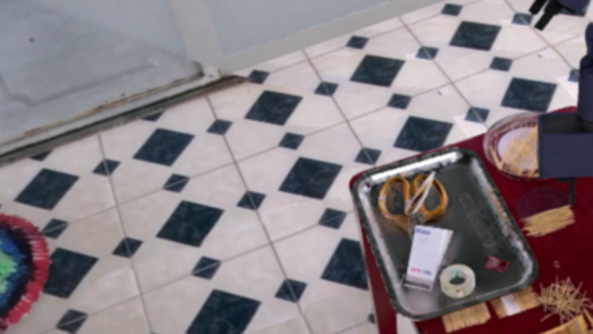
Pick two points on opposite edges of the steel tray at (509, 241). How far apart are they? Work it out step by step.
Real span ≈ 21.5 cm
Opposite edges: (374, 256), (507, 207)
Apparent span = sqrt((507 - 374)^2 + (256 - 207)^2) = 142 px
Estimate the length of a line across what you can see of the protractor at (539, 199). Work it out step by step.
Real span ≈ 8.5 cm
Opposite edges: (516, 207), (566, 191)
Apparent span = sqrt((566 - 516)^2 + (207 - 191)^2) = 52 px
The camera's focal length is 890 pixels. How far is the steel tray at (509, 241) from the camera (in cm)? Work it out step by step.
Distance from the camera = focal length * real span / apparent span = 890 * 21.5 / 142 = 134.8 cm
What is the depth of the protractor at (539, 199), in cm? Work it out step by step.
Distance from the camera = focal length * real span / apparent span = 890 * 8.5 / 52 = 145.5 cm
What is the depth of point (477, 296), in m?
1.237
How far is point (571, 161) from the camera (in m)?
1.232
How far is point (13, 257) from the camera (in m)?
2.052
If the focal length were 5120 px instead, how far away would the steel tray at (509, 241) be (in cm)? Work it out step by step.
Distance from the camera = focal length * real span / apparent span = 5120 * 21.5 / 142 = 775.2 cm
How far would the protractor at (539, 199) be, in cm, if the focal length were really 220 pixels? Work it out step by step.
Distance from the camera = focal length * real span / apparent span = 220 * 8.5 / 52 = 36.0 cm
